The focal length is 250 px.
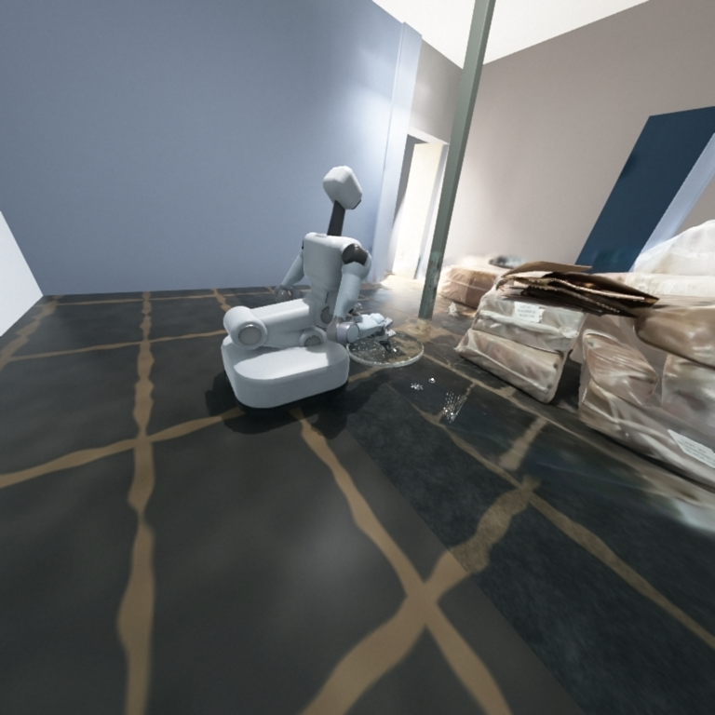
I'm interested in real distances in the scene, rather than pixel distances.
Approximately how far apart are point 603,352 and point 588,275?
1.655 ft

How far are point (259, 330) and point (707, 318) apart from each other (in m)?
2.107

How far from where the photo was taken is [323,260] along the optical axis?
1146 mm

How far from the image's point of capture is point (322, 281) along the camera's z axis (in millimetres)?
1195

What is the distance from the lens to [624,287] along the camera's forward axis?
1394 millimetres

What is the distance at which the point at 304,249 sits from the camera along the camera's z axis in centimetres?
127.5

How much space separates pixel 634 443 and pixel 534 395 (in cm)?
49.5

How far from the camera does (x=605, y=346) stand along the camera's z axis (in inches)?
53.91

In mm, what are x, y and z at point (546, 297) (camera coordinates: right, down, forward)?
(1291, -411, 1696)

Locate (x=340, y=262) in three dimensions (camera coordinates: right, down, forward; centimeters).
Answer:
(-8.0, -44.1, 114.4)

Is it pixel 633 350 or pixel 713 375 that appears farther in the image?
pixel 633 350

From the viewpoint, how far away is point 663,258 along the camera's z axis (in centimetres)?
157.9

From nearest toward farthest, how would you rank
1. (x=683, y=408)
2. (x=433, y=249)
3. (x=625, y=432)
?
(x=683, y=408), (x=625, y=432), (x=433, y=249)

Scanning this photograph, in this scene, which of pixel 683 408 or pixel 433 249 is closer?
pixel 683 408

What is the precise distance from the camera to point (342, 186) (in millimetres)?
1075

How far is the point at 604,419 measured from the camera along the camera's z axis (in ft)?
4.682

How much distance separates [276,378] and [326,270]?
0.543 meters

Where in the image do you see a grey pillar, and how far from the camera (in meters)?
(431, 284), 2.228 meters
